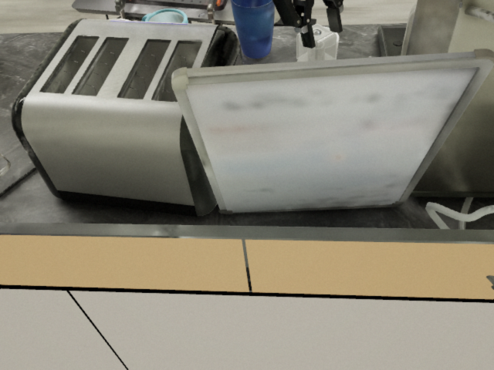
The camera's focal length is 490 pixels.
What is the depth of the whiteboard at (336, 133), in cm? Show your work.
Physical span ≈ 27.1 cm
Edges: (193, 143), (454, 126)
Span in the image = √((454 - 193)² + (143 - 126)²) = 262 px
Depth = focal length × physical span / span in the image = 490 × 27.1 / 262 = 50.7 cm
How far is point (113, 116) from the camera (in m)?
0.63
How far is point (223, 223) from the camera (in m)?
0.73
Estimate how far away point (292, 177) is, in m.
0.61
